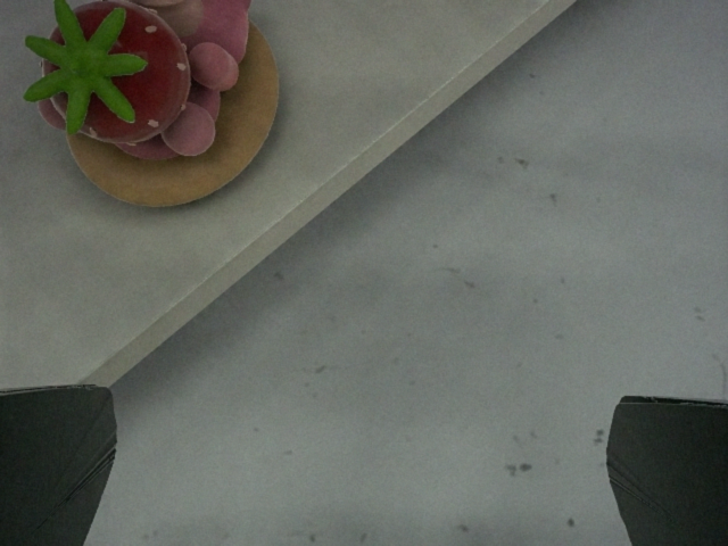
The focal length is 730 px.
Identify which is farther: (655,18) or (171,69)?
(655,18)

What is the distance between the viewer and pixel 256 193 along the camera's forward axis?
0.637ft

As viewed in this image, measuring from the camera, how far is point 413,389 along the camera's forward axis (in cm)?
24.0

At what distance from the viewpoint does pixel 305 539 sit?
0.222m

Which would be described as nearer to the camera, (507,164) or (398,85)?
(398,85)

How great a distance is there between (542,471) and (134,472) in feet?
0.421

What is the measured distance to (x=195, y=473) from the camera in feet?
0.750

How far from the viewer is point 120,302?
0.599 feet

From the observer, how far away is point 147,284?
18.4 centimetres

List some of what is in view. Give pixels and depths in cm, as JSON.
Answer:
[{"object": "pink animal toy", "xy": [173, 139], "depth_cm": 16.5}]

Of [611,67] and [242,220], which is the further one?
[611,67]

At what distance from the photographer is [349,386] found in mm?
240

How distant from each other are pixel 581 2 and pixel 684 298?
130mm

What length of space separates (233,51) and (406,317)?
0.108 m

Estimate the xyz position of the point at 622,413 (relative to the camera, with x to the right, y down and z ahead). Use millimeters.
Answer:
(40, 22, 113)

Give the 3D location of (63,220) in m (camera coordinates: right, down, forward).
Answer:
(-0.079, -0.014, 0.190)

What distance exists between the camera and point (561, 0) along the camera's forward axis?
22.7cm

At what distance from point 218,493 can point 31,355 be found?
7.8 cm
